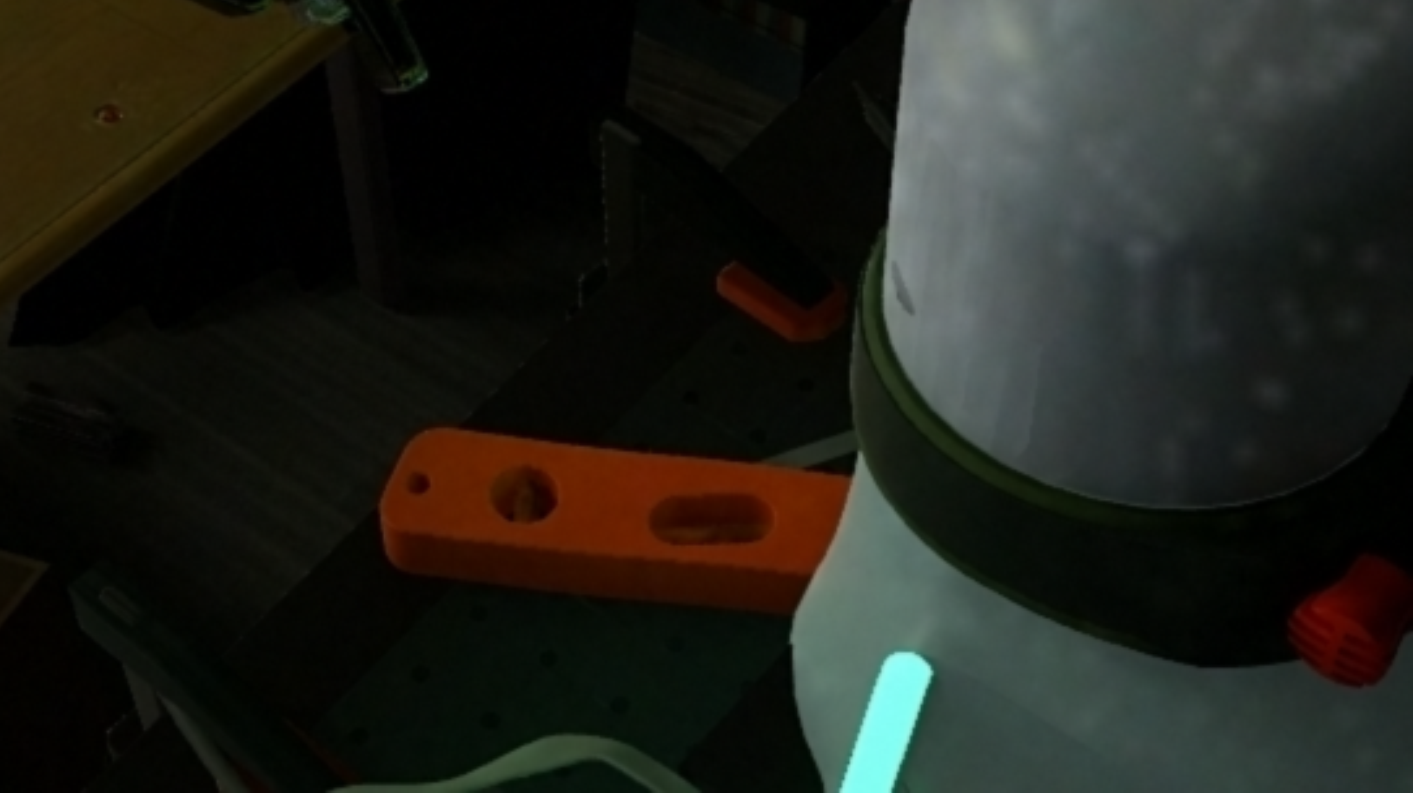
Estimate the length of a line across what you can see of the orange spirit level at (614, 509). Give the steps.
True span ≈ 4.3 cm
Opposite edges: (604, 597), (621, 451)
Span in pixels = sqrt((621 - 604)^2 + (597 - 451)^2) = 147 px
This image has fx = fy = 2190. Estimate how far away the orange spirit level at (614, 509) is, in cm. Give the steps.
Distance = focal length * true span / span in pixels = 2190 * 4.3 / 147 = 64.1 cm
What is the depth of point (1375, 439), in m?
0.44
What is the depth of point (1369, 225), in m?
0.38
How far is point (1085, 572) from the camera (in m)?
0.43
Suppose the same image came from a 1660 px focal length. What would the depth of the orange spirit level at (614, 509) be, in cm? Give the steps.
Distance = focal length * true span / span in pixels = 1660 * 4.3 / 147 = 48.6 cm
